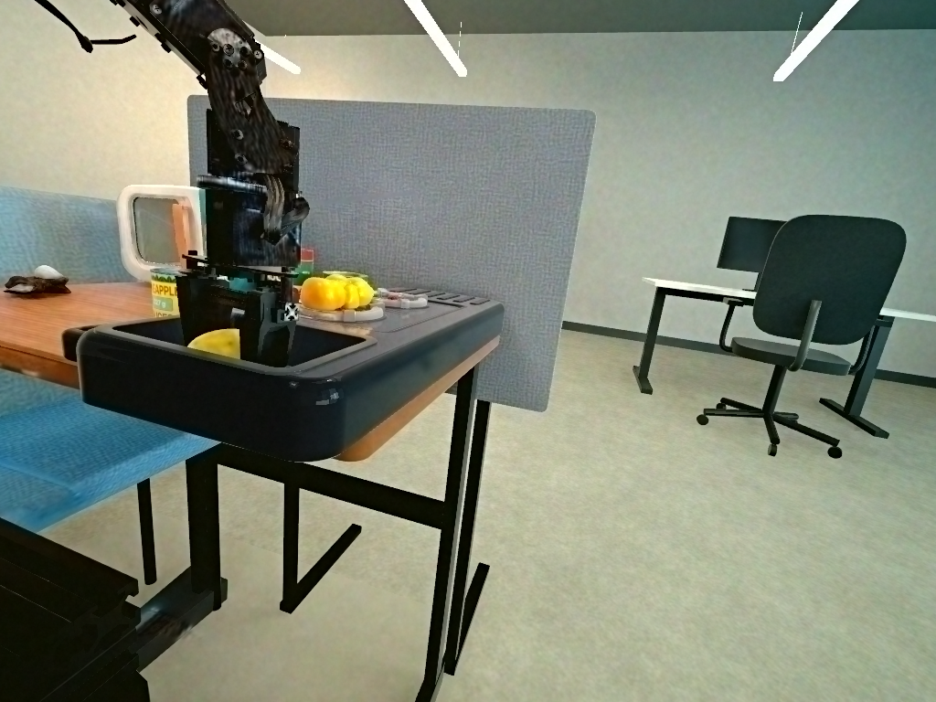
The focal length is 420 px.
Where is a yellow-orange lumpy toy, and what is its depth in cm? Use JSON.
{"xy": [333, 295], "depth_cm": 36.4}
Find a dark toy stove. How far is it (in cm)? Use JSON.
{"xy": [419, 345], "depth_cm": 31.8}
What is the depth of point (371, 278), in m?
0.700
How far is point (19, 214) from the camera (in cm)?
62.4
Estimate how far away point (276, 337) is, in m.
0.266
